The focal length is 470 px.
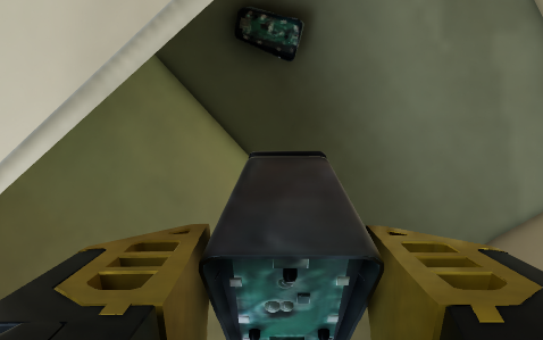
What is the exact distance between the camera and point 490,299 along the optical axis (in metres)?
0.07

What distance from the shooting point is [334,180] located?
128 millimetres

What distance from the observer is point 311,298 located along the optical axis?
0.13m

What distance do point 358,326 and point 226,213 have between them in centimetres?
47.0

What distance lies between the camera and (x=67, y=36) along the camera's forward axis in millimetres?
76

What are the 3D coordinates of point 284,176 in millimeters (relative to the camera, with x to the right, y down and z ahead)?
(4, 2, 129)

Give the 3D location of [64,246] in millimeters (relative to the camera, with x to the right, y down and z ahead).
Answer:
(-109, 40, 248)

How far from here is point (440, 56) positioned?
50.4 centimetres

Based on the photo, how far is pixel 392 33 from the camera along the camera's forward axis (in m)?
0.49

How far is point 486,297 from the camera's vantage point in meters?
0.07

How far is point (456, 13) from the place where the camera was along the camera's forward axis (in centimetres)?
48.1

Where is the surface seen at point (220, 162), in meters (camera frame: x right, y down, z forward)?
(-0.052, -0.009, 0.483)

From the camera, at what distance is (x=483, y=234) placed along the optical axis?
0.63 metres
